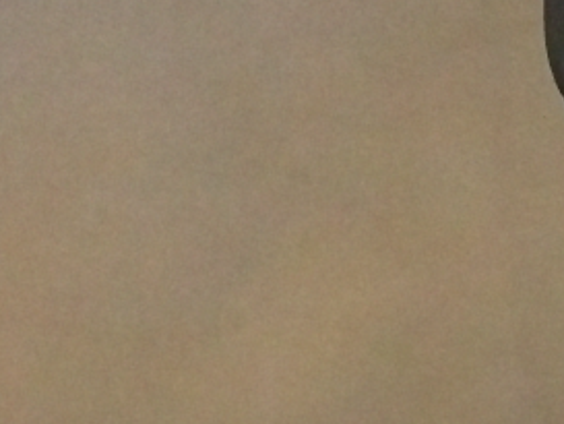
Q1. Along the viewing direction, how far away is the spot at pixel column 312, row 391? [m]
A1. 0.863 m

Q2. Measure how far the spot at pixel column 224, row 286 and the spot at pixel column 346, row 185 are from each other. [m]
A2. 0.033 m

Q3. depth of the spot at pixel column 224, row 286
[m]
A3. 0.884 m

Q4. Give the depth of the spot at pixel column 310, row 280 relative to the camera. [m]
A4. 0.885 m

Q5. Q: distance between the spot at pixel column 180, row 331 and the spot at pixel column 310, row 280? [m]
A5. 0.025 m

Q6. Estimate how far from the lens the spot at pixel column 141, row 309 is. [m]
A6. 0.880 m

